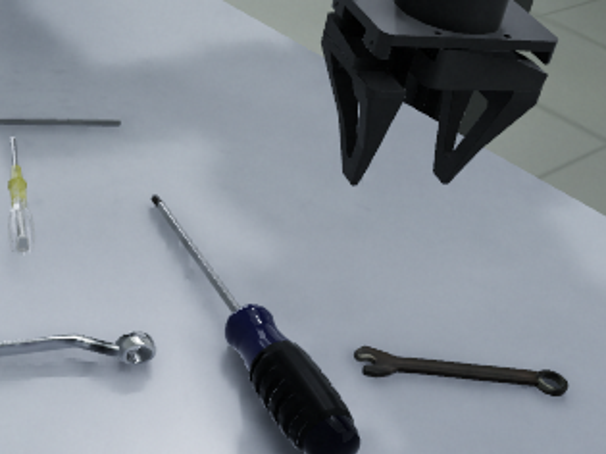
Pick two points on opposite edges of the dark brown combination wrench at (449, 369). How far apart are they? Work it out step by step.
Actual size ≈ 12.8 cm
Endpoints: (355, 360), (567, 382)
Size in the image = √((567 - 355)² + (382 - 360)²) = 213 px
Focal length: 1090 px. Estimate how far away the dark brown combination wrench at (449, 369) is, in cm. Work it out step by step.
Distance = focal length × actual size / size in the image = 1090 × 12.8 / 213 = 65.5 cm
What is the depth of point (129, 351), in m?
0.590
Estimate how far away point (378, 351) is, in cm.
63.2
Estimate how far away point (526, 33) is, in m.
0.551
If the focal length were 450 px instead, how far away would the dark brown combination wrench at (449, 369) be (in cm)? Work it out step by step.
Distance = focal length × actual size / size in the image = 450 × 12.8 / 213 = 27.0 cm
